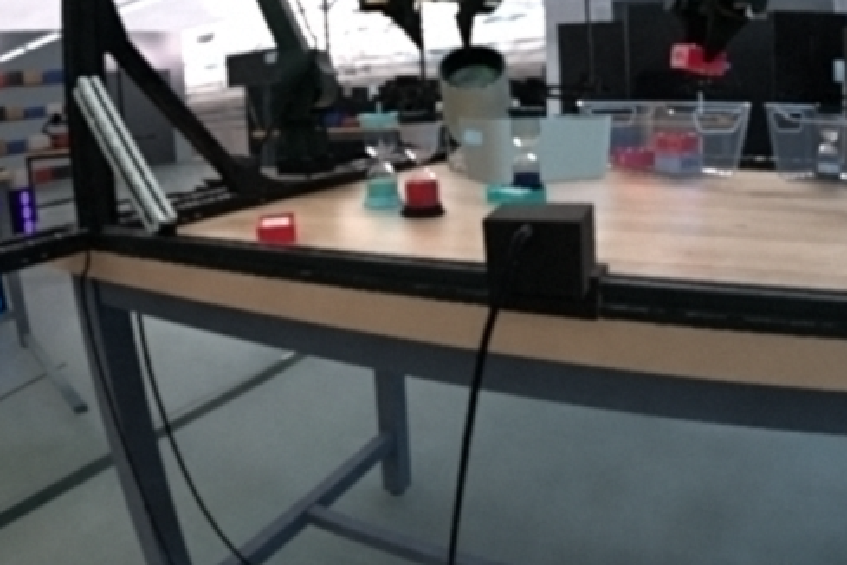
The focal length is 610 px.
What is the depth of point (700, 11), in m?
0.690
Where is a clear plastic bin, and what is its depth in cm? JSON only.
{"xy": [695, 137], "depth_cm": 71.9}
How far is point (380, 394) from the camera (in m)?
1.282
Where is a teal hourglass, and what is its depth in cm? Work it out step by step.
Position in the image: (388, 188)
Endpoints: (377, 114), (383, 209)
Size in pixels = sqrt((383 - 377)^2 + (209 - 114)^2) = 95 px
Actual size ≈ 10.2 cm
Distance = focal length * actual size / size in pixels = 610 * 10.2 / 95 = 65.5 cm
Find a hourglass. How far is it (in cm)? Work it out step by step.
Position in the image: (416, 129)
Endpoints: (418, 112), (423, 218)
Size in pixels = sqrt((423 - 418)^2 + (218 - 112)^2) = 106 px
Actual size ≈ 10.1 cm
Distance = focal length * actual size / size in pixels = 610 * 10.1 / 106 = 58.1 cm
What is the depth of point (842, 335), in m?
0.233
